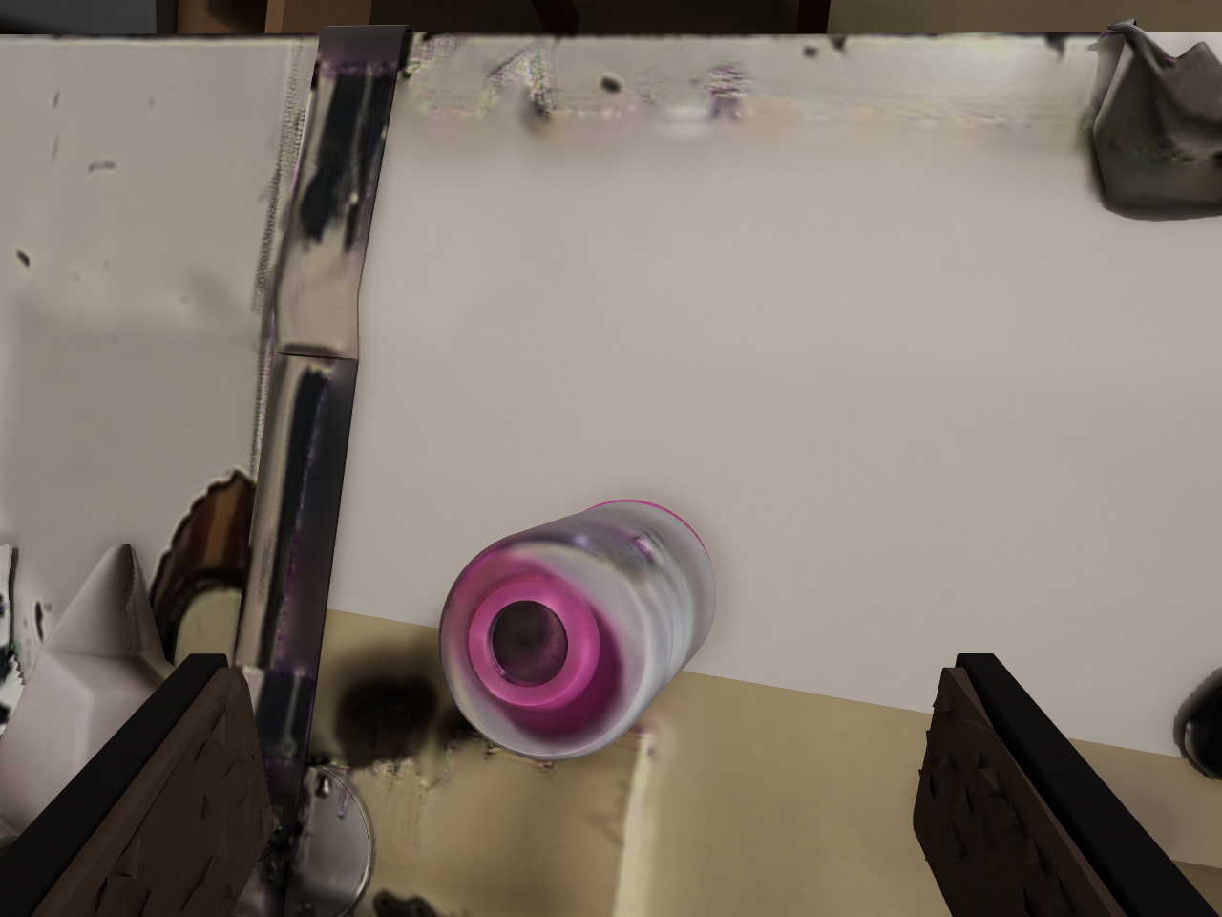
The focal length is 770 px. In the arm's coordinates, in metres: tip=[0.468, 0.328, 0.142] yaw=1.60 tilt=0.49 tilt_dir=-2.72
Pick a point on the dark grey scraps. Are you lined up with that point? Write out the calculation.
Dark grey scraps: at (1162, 96)
Spot straight below the gripper: (683, 623)
Gap right in the picture ≈ 0.137 m
Gap up in the picture ≈ 0.149 m
Picture right, in the arm's axes = (cos(yaw), sin(yaw)) = (cos(1.60), sin(1.60)) = (-0.029, 1.000)
Picture up, in the arm's axes = (-sin(yaw), cos(yaw)) = (-1.000, -0.029)
Move = gap right · picture right + gap up · picture up = 0.137 · (-0.029, 1.000) + 0.149 · (-1.000, -0.029) = (-0.153, 0.133) m
Target = tip + move = (0.468, 0.328) + (-0.153, 0.133) = (0.315, 0.461) m
Distance to move = √((-0.153)² + 0.133²) = 0.203 m
Lined up (within 0.02 m)? 0.203 ≥ 0.02, so no
